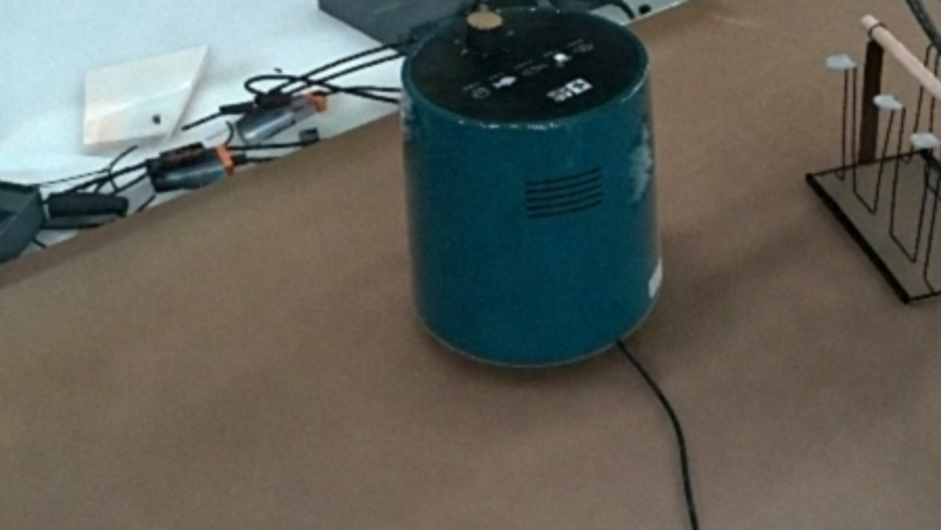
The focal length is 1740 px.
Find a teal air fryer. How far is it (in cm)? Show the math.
Position in the image: (541, 280)
Endpoints: (520, 6), (541, 366)
Apparent span = sqrt((541 - 520)**2 + (366 - 6)**2) = 361 px
True span ~ 32.5 cm
Depth = focal length * true span / apparent span = 1740 * 32.5 / 361 = 156.6 cm
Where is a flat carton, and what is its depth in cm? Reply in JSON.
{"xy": [155, 101], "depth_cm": 200.4}
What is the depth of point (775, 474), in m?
1.44
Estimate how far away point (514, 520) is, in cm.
140.6
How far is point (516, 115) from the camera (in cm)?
143.1
